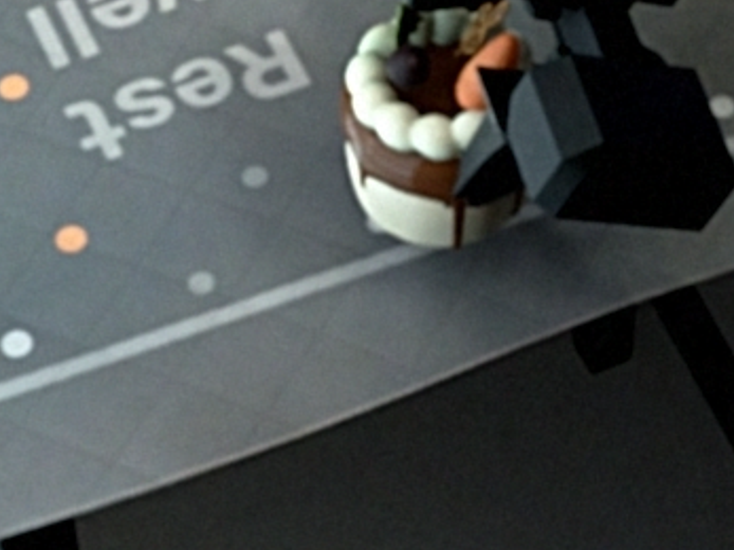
(1) The spot at (53, 64) — depth, in centimetres? Tell me briefly.
Solution: The camera is 106.3cm from the spot at (53, 64).
(2) The spot at (692, 180) — depth, in centimetres? Tell me briefly.
Solution: The camera is 86.2cm from the spot at (692, 180).
(3) The spot at (684, 24) — depth, in centimetres? Tell me briefly.
Solution: The camera is 106.9cm from the spot at (684, 24).
(4) The spot at (26, 496) — depth, in centimetres? Tell me briefly.
Solution: The camera is 96.3cm from the spot at (26, 496).
(5) The spot at (24, 309) — depth, in centimetres? Tell me briefly.
Solution: The camera is 100.3cm from the spot at (24, 309).
(6) The spot at (297, 193) — depth, in centimetres? Tell me briefly.
Solution: The camera is 102.9cm from the spot at (297, 193).
